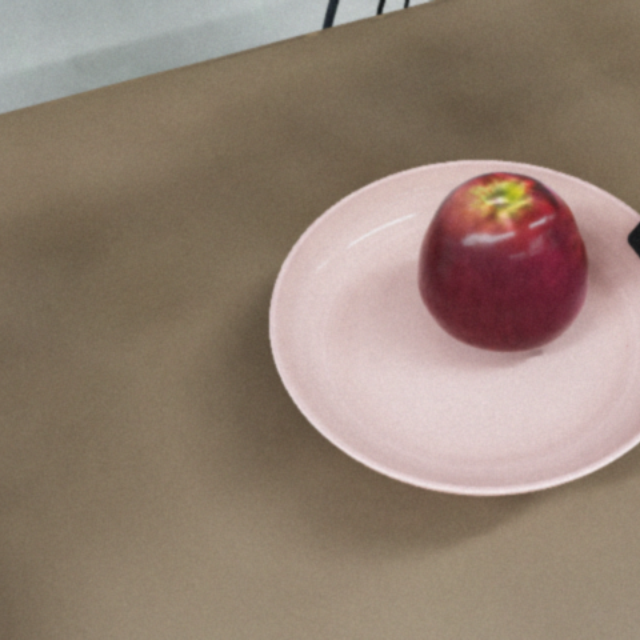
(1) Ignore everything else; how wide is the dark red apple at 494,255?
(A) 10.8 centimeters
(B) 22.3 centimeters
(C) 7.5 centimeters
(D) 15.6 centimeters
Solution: C
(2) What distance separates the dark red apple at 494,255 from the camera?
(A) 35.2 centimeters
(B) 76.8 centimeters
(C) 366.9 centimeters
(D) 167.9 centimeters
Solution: A
